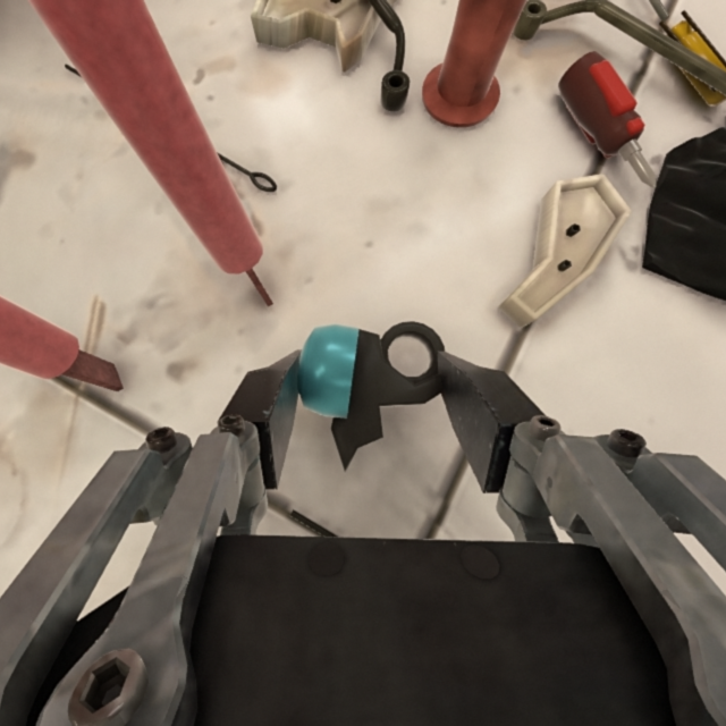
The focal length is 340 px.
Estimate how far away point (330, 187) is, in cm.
18.5
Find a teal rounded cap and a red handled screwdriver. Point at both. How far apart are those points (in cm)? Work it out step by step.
Teal rounded cap: at (343, 368), depth: about 10.4 cm
Red handled screwdriver: at (605, 127), depth: about 17.1 cm
Gap across the image: about 18.0 cm
Depth gap = 17.1 - 10.4 = 6.7 cm
Straight-line distance = sqrt(gap across the image^2 + depth gap^2) = sqrt(18.0^2 + 6.7^2) = 19.2 cm
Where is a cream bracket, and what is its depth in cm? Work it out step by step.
Location: (581, 209)
Edge pixels: (512, 321), (605, 175)
Size in pixels = sqrt((605 - 512)^2 + (321 - 175)^2) = 173 px
Physical size: about 8.5 cm
Distance = focal length * physical size / size in pixels = 340 * 8.5 / 173 = 16.7 cm
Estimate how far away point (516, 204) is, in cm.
18.0
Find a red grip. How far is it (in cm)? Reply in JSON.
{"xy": [474, 94], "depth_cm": 17.8}
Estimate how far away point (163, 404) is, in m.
0.167
